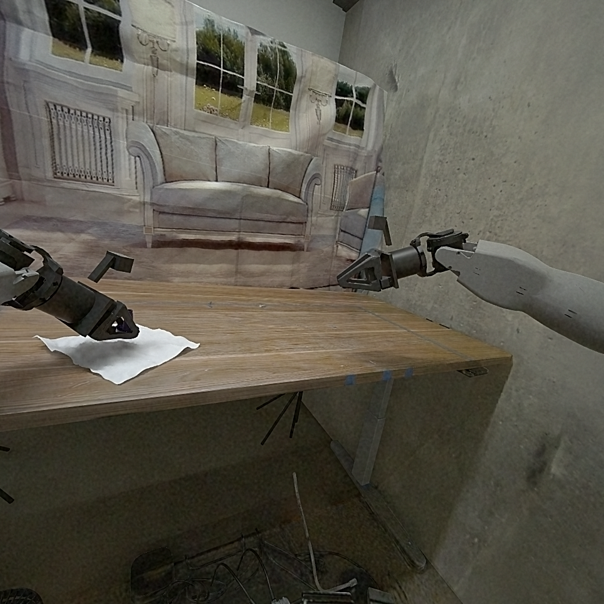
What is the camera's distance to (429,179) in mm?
1217

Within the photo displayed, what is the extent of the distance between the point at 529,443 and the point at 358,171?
3.868 feet

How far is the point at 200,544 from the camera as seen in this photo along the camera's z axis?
107.2 cm

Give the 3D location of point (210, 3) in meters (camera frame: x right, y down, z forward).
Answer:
(-0.449, -1.461, 1.476)

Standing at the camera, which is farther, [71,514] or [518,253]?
[71,514]

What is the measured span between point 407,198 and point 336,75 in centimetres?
55.5

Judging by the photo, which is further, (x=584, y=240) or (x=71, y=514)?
(x=71, y=514)

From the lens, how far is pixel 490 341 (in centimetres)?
97.8

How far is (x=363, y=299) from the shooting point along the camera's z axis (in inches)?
53.99

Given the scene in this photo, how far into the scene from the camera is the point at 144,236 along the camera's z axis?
3.227 feet

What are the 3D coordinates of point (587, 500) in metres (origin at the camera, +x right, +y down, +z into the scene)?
(0.714, 0.497, 0.754)

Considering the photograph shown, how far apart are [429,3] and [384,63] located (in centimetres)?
26.6

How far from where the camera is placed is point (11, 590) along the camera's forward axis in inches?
31.42

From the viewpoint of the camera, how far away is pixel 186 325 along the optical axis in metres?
0.714

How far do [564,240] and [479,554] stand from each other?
100.8 centimetres

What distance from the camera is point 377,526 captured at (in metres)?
1.251

